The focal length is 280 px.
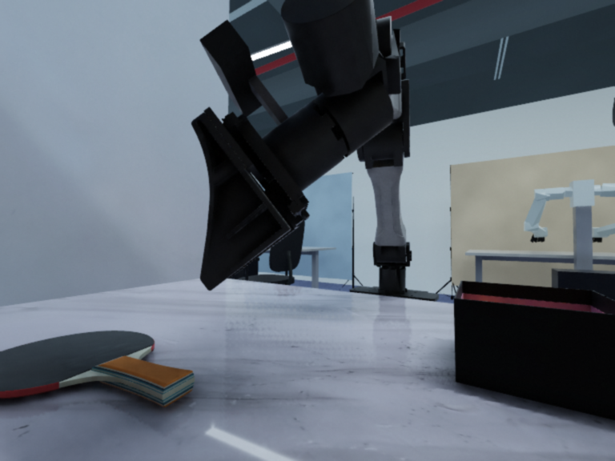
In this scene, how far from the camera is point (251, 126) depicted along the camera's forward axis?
8.35 inches

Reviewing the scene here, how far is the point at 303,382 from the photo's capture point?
25.7 cm

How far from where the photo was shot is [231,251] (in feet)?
0.693

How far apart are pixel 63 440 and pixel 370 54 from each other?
322 mm

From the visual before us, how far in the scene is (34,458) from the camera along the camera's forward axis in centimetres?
16.9

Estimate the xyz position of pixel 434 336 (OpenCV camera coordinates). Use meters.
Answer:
(0.170, 0.142, 0.380)

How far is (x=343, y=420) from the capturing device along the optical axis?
0.204 metres

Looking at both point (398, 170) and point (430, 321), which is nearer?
point (430, 321)

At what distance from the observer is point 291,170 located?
22.5 centimetres

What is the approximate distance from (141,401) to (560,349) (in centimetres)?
33.3

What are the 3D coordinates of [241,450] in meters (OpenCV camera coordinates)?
(-0.041, 0.136, 0.175)

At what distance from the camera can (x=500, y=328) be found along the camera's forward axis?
0.241 meters

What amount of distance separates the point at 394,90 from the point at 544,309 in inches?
8.87

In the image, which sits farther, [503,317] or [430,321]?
[430,321]

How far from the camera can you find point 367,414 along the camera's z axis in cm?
21.1

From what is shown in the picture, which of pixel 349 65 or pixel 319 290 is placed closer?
pixel 349 65

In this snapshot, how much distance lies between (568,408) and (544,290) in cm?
14.2
